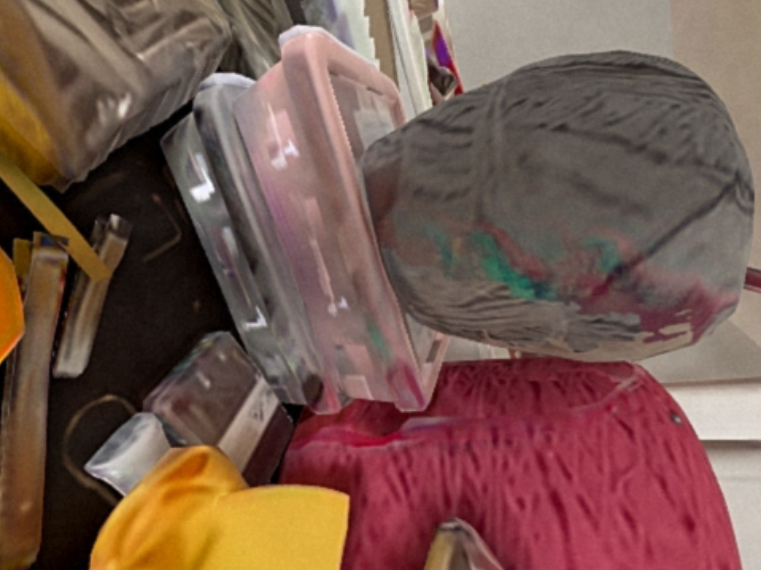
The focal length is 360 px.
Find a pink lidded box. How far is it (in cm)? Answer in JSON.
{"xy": [293, 167], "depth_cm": 11.3}
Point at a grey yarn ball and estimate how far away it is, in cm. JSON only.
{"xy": [648, 231], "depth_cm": 8.3}
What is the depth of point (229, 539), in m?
0.099
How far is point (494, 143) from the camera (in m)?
0.094
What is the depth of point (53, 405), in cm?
9.0
